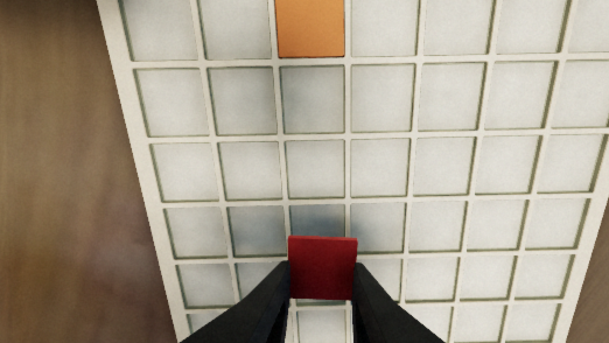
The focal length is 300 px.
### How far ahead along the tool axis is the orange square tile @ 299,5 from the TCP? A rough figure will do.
Approx. 5 cm.

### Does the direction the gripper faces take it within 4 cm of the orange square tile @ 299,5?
No.

